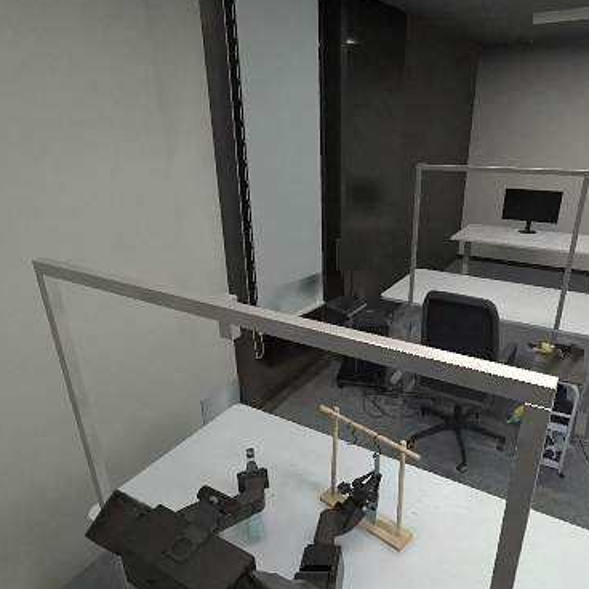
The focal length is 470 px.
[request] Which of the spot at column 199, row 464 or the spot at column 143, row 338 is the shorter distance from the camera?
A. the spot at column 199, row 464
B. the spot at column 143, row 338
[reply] A.
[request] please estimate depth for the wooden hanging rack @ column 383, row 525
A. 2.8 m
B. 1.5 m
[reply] B.
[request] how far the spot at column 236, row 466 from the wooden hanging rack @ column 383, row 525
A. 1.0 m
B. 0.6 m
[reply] B.
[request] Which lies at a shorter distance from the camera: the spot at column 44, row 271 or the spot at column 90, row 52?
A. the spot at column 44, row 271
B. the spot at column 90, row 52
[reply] A.
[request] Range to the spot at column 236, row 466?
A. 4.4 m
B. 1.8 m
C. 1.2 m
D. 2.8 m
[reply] B.
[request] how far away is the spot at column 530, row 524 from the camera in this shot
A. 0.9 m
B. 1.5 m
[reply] B.
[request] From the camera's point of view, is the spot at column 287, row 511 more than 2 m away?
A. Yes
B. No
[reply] B.
